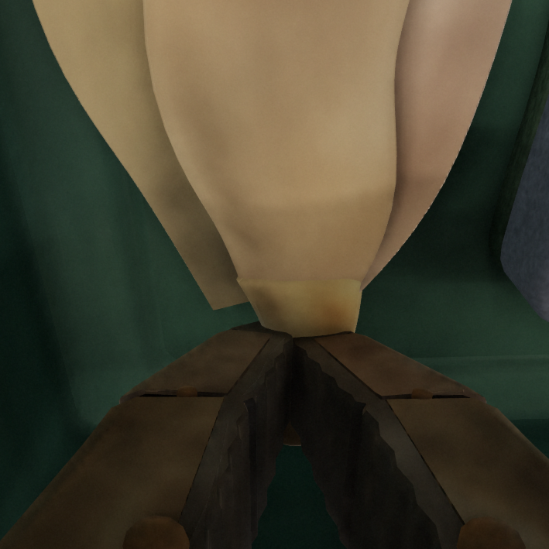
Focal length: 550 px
<question>Depth order question: does the spot at <217, 56> come after the spot at <464, 272> going away from the camera? (yes/no)</question>
<answer>No</answer>
<question>I need to know if the spot at <91, 57> is closer than 20 cm to the camera. (yes/no)</question>
<answer>Yes</answer>
<question>what depth is the spot at <120, 259> at</question>
<answer>Roughly 14.1 cm from the viewpoint.</answer>
